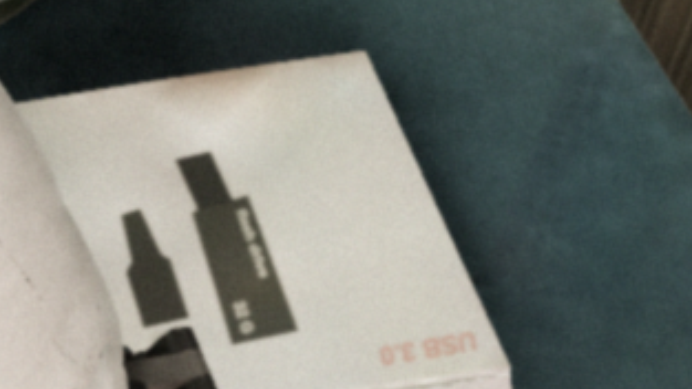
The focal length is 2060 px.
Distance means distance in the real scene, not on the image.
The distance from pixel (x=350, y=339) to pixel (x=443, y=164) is 5.7 inches.
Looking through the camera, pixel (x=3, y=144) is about 15.8 inches away.
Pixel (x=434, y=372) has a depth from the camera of 29.2 inches.
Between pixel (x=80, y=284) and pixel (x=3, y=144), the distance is 3.5 inches.
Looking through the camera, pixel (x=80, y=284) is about 19.1 inches away.
